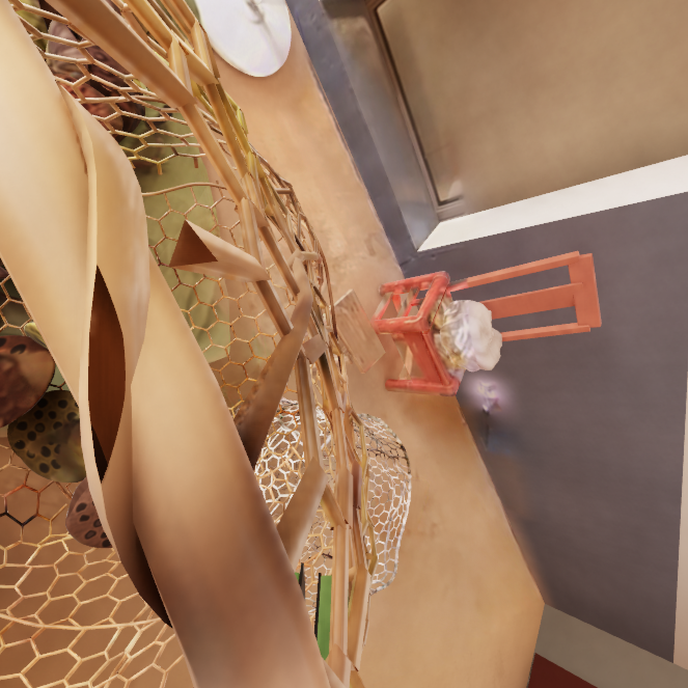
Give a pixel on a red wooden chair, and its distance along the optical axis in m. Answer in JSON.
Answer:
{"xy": [445, 380], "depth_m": 1.324}

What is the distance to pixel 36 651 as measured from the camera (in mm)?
304

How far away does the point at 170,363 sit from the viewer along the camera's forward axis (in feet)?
0.055

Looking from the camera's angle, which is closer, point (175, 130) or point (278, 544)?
point (278, 544)

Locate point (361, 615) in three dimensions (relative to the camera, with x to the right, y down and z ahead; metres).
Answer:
(0.003, 0.052, 0.064)

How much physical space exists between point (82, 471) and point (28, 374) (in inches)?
5.06

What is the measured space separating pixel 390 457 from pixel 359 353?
0.344 m

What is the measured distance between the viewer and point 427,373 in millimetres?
1355

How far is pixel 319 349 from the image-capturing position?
68 mm

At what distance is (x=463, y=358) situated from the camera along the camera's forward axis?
4.141ft

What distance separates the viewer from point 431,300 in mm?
1204

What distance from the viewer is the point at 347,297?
111.5 cm

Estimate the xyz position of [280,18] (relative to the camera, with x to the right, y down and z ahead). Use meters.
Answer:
(-0.191, -0.976, 1.081)

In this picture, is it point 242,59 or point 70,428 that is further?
point 242,59

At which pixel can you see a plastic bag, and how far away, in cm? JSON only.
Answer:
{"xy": [462, 331], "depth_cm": 118.2}

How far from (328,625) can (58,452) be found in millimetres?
493

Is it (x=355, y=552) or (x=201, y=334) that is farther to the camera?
(x=201, y=334)

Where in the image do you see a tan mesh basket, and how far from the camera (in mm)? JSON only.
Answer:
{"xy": [183, 514], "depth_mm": 15}

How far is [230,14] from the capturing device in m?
0.959

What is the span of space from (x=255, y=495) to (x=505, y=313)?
1.381m
